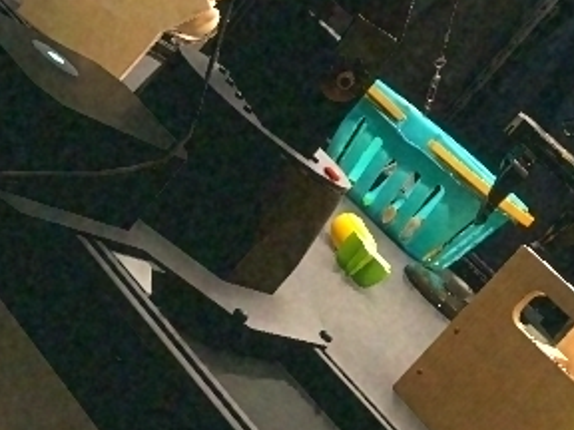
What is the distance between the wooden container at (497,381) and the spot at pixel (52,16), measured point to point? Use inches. 17.2 inches
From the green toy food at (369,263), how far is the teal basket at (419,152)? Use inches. 14.7 inches
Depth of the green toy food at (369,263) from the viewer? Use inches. 36.7 inches
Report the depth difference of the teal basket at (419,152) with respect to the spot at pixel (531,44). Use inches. -17.1 inches
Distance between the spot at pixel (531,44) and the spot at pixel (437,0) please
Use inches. 10.3 inches
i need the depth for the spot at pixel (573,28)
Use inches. 66.3 inches
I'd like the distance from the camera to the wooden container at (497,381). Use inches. 27.4 inches
